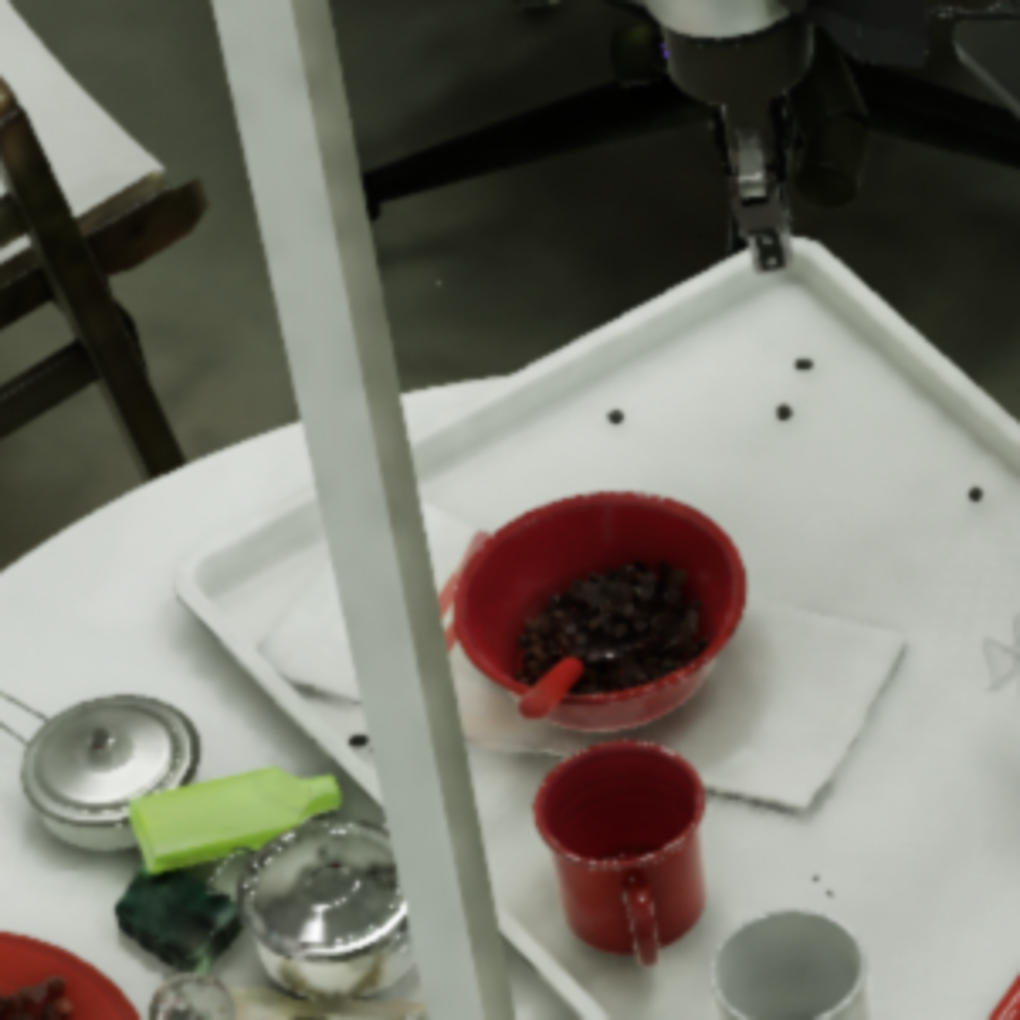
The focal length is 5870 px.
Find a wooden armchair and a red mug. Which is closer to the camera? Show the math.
Wooden armchair: at (1, 198), depth ≈ 396.6 cm
Red mug: at (625, 859), depth ≈ 319.4 cm
Comparison: 319.4 < 396.6
Answer: red mug
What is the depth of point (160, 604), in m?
3.378
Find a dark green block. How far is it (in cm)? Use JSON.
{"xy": [167, 913], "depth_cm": 317.8}
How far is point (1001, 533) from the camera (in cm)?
335.6
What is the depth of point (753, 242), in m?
3.089
